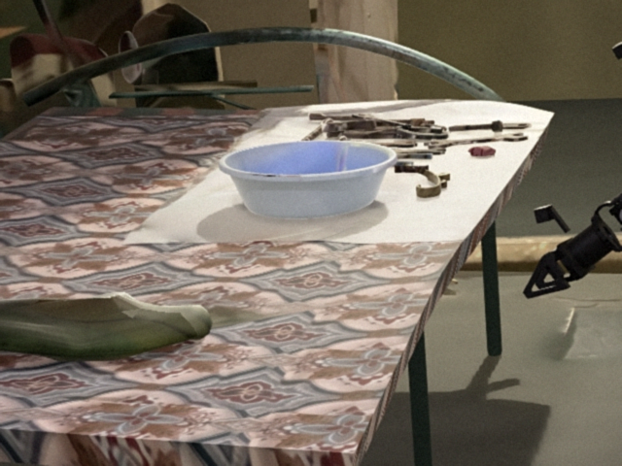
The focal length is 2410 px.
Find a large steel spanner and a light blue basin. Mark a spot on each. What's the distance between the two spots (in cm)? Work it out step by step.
Large steel spanner: at (437, 145), depth ≈ 470.0 cm
Light blue basin: at (321, 191), depth ≈ 419.9 cm
Offset across the image ≈ 25.0 cm
Depth offset = 470.0 - 419.9 = 50.1 cm
Distance = sqrt(offset across the image^2 + depth offset^2) = sqrt(25.0^2 + 50.1^2) = 56.0 cm
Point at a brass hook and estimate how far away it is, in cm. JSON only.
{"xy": [432, 191], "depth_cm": 432.9}
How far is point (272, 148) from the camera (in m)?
4.452
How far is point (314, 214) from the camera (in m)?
4.225
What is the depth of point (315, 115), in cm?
497.5
